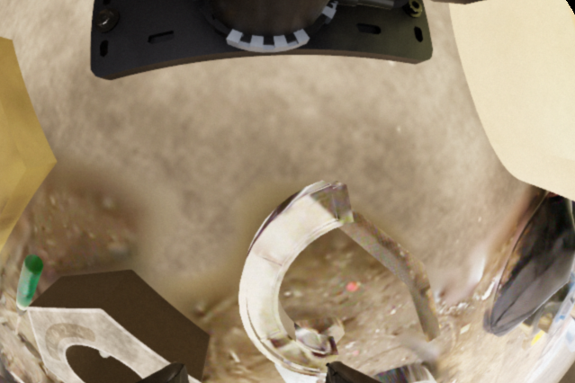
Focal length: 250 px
Up or down in image to aim the gripper at the yellow rectangular block located at x=3, y=146 = up
remaining gripper advance to the green handled screwdriver located at x=34, y=264 (cm) = 6.5
fingertip-to-green handled screwdriver located at x=34, y=264 lateral offset (cm; count right as positive) = -17.4
fingertips to the curved half ring located at x=261, y=279 (cm) = 5.8
the bent brown strip located at x=427, y=312 horizontal side vs hand = right
horizontal and vertical fingertip correction for the surface at x=286, y=380 (cm; use signs: + is right and up) = [+2.6, -9.4]
the dark grey bag located at x=522, y=277 forward separation from the jaw tips along the tool axis (cm) = 6.6
